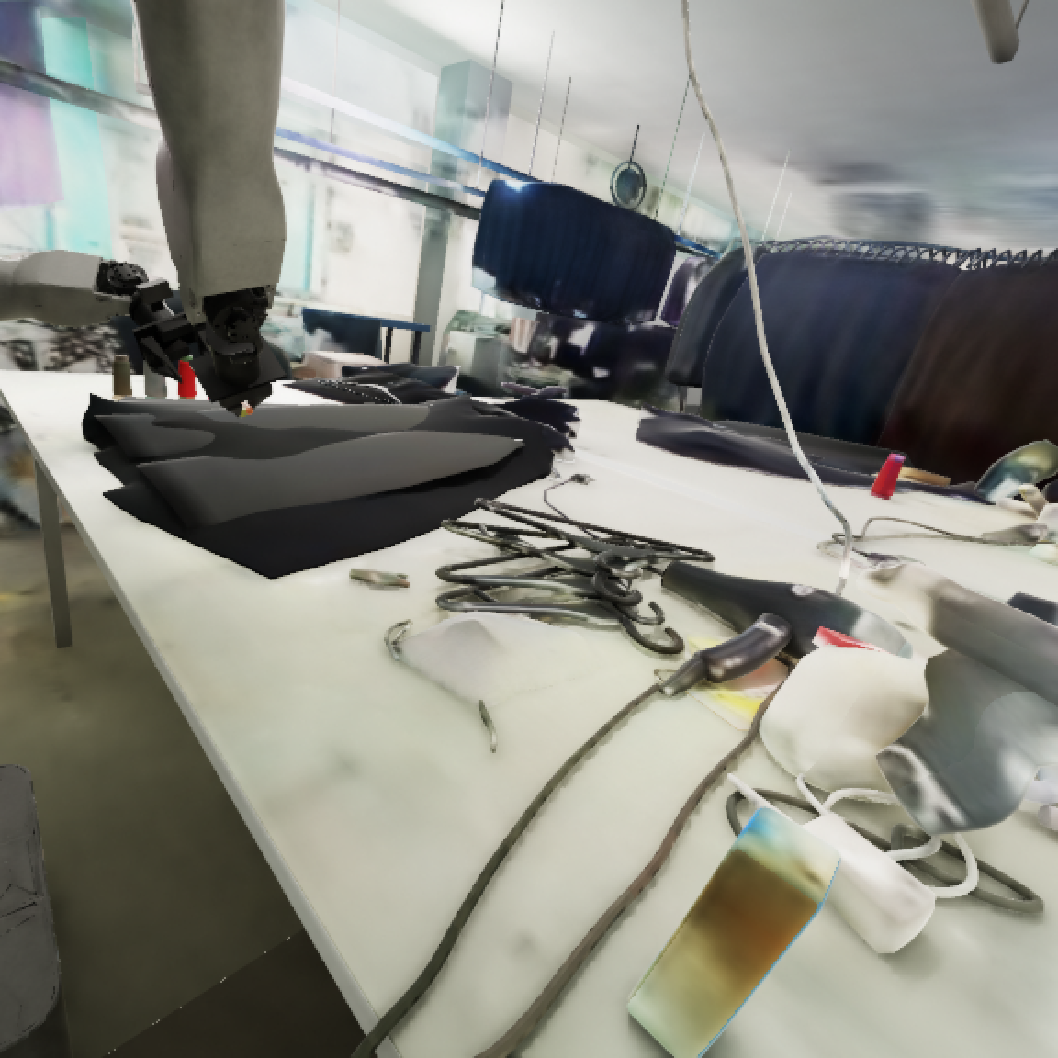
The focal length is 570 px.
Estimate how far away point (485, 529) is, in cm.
81.4
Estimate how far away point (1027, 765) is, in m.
0.383
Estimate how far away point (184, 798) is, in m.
1.303
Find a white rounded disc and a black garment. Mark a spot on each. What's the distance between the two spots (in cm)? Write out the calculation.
White rounded disc: pixel (856, 711), depth ≈ 45.8 cm
Black garment: pixel (412, 461), depth ≈ 104.5 cm
Offset in the image plane ≈ 48.9 cm
Depth offset = 104.5 - 45.8 = 58.7 cm
Straight-line distance = sqrt(offset in the image plane^2 + depth offset^2) = sqrt(48.9^2 + 58.7^2) = 76.4 cm
